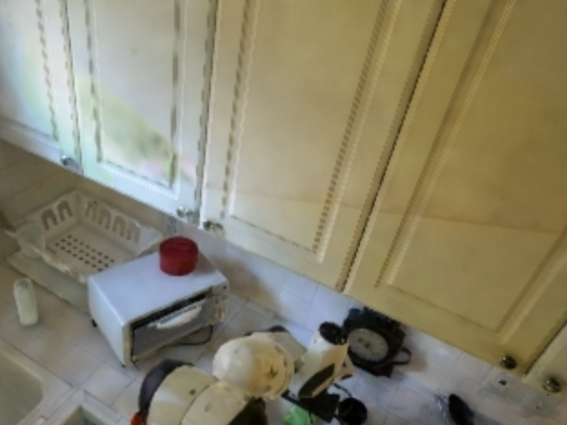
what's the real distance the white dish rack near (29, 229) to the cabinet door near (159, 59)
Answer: 97.7 cm
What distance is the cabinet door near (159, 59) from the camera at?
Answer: 101.0 cm
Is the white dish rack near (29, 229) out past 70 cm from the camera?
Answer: yep
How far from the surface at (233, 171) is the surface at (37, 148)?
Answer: 64.1 cm
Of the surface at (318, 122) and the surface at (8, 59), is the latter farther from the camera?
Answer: yep
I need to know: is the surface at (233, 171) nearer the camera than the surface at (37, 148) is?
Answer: yep
